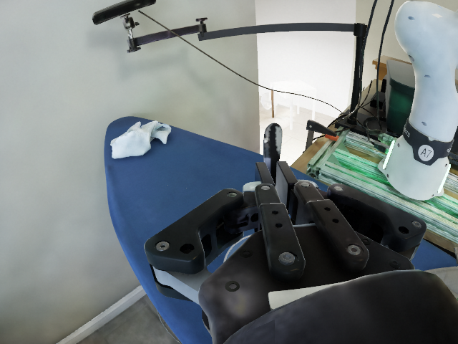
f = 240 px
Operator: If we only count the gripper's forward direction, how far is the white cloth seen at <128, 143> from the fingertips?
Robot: 30.7 cm.
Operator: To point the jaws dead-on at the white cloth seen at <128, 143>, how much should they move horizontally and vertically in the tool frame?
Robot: Left: 24.5 cm; down: 6.8 cm.
